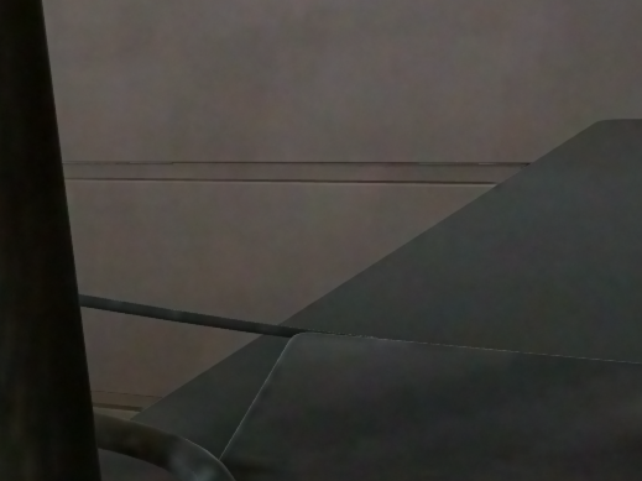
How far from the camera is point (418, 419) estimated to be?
13.69 inches

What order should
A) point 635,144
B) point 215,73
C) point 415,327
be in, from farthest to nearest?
point 215,73, point 635,144, point 415,327

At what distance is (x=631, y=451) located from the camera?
314mm

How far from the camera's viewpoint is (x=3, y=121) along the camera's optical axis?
28.3cm

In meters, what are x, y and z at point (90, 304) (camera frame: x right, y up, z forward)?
(-0.077, -0.022, 0.424)

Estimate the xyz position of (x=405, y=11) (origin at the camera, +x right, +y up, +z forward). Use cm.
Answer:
(8.2, 22.3, 122.5)

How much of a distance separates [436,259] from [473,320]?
0.11 m

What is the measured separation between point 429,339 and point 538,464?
186mm

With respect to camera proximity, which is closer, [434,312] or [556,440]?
[556,440]

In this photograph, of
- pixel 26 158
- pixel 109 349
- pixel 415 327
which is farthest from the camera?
pixel 109 349

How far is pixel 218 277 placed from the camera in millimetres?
1396

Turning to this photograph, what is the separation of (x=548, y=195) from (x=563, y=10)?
46.2 centimetres

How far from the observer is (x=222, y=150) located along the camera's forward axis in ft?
4.44

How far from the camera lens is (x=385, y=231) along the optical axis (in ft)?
4.24

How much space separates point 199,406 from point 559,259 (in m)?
0.23

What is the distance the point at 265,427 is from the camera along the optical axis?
35.2 cm

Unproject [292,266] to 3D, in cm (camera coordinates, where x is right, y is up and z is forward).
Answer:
(-3.1, -2.8, 135.1)

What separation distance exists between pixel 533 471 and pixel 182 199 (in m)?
1.11

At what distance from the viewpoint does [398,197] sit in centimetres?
127.6

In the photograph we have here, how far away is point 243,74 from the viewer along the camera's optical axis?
132.0cm

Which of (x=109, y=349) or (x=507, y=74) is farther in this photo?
(x=109, y=349)

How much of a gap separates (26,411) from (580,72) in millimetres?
942

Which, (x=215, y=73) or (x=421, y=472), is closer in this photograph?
(x=421, y=472)
